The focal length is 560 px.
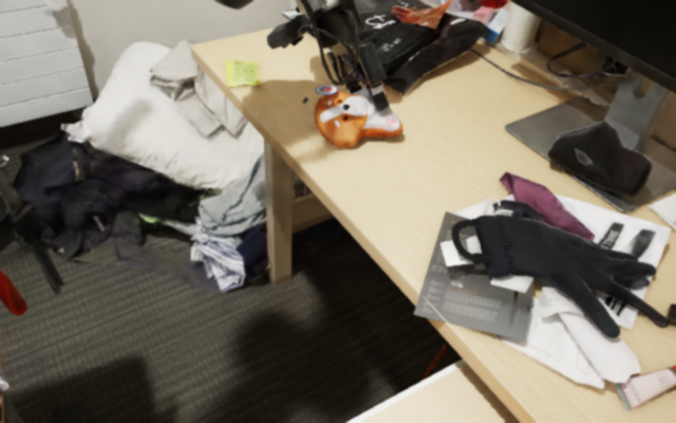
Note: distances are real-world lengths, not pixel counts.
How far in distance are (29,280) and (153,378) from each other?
51.9cm

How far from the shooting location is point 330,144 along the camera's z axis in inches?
35.14

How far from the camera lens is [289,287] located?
165.3cm

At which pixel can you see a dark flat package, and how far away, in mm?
(486,309), 648 mm

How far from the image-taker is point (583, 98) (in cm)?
103.5

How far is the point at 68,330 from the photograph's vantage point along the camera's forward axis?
149.6 cm

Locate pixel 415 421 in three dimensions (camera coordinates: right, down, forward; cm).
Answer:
(8.8, 23.7, 63.4)

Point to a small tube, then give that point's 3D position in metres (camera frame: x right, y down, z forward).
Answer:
(636, 388), at (0.311, 0.185, 0.584)

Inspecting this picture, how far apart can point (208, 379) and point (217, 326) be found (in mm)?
162

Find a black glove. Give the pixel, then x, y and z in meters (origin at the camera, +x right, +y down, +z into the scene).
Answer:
(498, 240), at (0.193, 0.035, 0.677)

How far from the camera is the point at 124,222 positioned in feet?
5.625

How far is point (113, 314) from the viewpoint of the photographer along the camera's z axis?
5.061 feet

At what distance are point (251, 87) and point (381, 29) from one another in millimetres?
333

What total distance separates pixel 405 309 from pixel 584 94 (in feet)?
2.676

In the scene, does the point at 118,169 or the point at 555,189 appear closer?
the point at 555,189

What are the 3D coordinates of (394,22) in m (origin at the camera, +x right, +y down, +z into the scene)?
(0.121, -0.404, 1.200)

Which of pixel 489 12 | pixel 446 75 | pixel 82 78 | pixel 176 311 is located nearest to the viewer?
pixel 446 75

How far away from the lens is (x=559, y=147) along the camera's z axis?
0.853 meters

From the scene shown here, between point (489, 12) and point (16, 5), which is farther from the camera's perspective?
point (16, 5)

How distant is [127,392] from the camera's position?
1.375 meters
